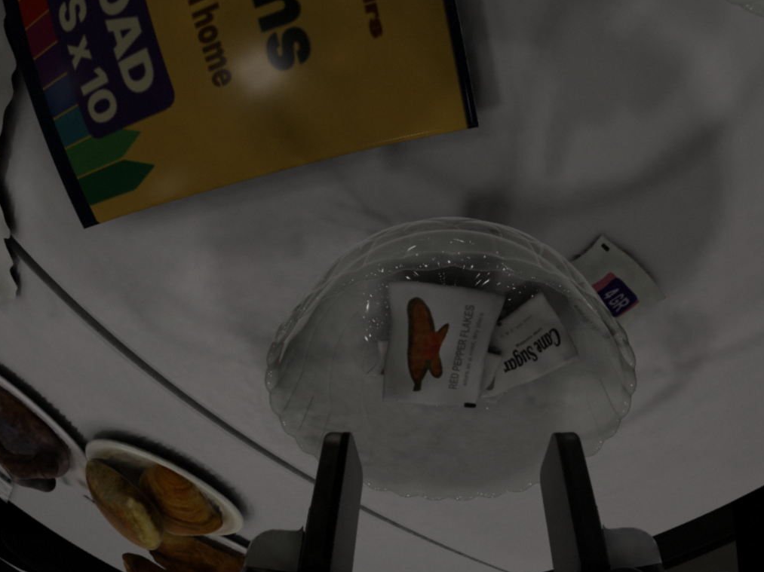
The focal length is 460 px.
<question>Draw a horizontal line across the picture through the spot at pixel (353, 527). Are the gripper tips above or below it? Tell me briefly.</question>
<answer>In the picture, the gripper tips are above the spot at pixel (353, 527).</answer>
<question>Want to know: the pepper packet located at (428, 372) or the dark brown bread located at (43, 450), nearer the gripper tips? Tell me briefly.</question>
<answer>The pepper packet is the closer one.</answer>
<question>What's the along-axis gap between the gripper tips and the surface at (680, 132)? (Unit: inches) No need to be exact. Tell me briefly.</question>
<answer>Estimated 3in.</answer>
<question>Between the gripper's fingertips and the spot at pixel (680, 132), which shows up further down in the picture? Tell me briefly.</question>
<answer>The gripper's fingertips are further down in the picture.</answer>
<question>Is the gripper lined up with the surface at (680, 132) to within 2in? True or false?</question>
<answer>false</answer>
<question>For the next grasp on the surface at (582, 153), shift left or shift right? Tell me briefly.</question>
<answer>Right, as far as I can tell.</answer>
